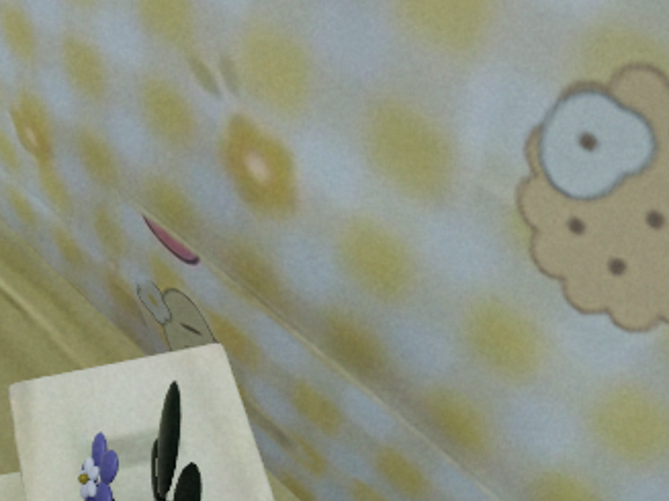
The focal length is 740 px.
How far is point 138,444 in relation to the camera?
0.616 feet

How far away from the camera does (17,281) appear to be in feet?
1.364

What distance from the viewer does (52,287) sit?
417 mm

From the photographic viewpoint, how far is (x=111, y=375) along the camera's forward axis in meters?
0.200

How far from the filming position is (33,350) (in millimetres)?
386

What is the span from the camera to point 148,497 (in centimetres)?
17.8

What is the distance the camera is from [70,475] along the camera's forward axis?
0.583 ft
